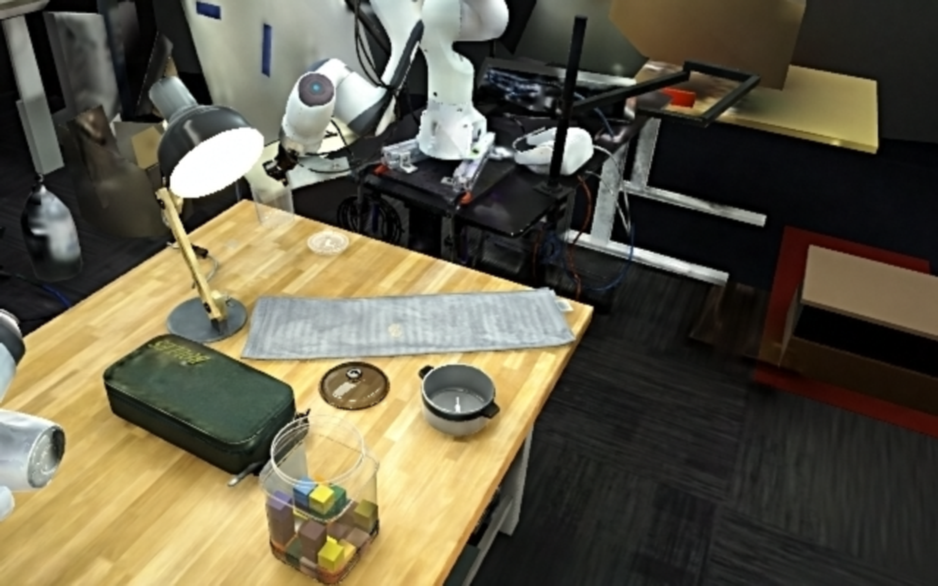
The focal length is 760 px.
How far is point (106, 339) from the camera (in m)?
1.416
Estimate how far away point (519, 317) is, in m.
1.547
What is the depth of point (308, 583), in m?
1.029
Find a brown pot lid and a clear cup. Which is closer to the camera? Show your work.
Brown pot lid: at (371, 384), depth ~ 133.3 cm
Clear cup: at (267, 188), depth ~ 175.3 cm
Comparison: 133.3 < 175.3
Answer: brown pot lid
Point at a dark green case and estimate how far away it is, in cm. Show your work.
Pixel: (220, 405)
Edges: (173, 445), (229, 356)
Span in the image = sqrt((229 - 173)**2 + (445 - 356)**2) = 105 px
Actual span ~ 16.9 cm
Distance from the camera = focal length * actual span / span in the image = 760 * 16.9 / 105 = 122.3 cm
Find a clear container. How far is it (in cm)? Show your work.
Pixel: (323, 447)
Edges: (319, 414), (319, 581)
Span in the image = 581 - 414 = 167 px
Actual span ~ 22.2 cm
Distance from the camera = focal length * actual span / span in the image = 760 * 22.2 / 167 = 101.0 cm
